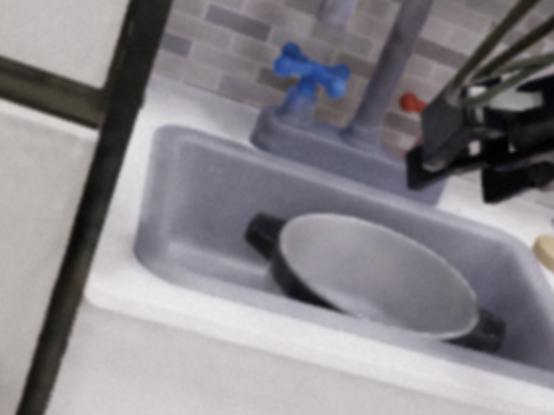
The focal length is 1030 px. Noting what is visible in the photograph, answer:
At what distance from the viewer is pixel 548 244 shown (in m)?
0.670

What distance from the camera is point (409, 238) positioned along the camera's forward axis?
0.645 metres

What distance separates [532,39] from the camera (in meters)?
0.321

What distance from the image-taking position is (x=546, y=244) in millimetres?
669

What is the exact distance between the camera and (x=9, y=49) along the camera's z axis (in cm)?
41.8

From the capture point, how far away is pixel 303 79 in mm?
652

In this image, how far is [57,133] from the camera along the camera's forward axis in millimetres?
428
